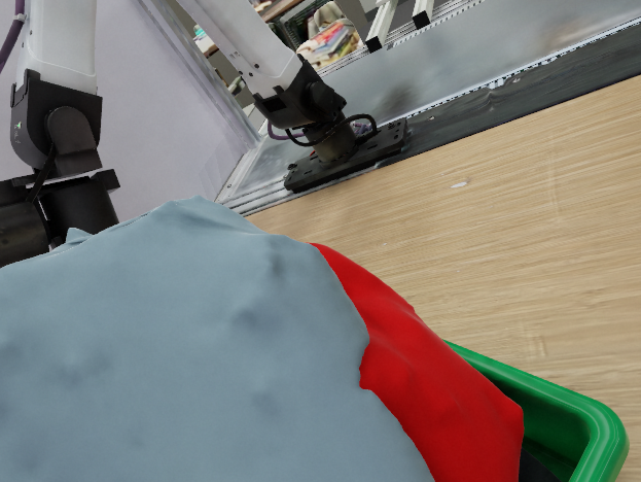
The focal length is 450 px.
In this picture, how far from the camera is pixel column 540, row 147, in centimetres? Leave out the unit.
47.1
How far off is pixel column 371, row 164 from whoever took this picture, in centimetres? Leave out the unit.
63.6
Would pixel column 424, row 391 be farther from the viewpoint than pixel column 614, row 387?
No
Which is the more distant of pixel column 421, row 24 and pixel column 361, row 170?
pixel column 421, row 24
Find the depth of pixel column 401, row 204. Answer in centimetres. Leave out the unit.
52.9
How far apart, point to point, are pixel column 614, row 387 and pixel column 401, row 204, in centimetres? Leave out the unit.
29.9
